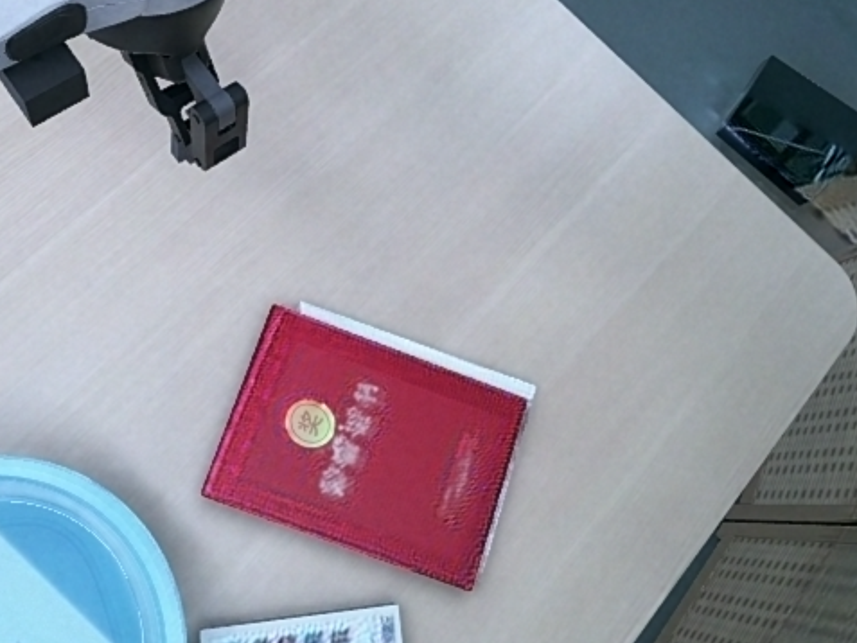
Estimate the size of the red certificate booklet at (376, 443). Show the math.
Real size: about 22.7 cm
Edges: (237, 393), (506, 490)
Size in the image = sqrt((506 - 237)^2 + (490 - 393)^2) = 286 px
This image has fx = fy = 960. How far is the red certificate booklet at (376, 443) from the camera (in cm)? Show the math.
Distance = focal length * real size / size in the image = 960 * 22.7 / 286 = 76.2 cm
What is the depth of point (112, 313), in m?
0.760
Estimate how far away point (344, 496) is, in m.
0.738
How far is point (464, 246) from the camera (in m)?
0.836
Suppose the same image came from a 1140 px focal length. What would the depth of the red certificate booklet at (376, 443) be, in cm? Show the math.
Distance = focal length * real size / size in the image = 1140 * 22.7 / 286 = 90.5 cm
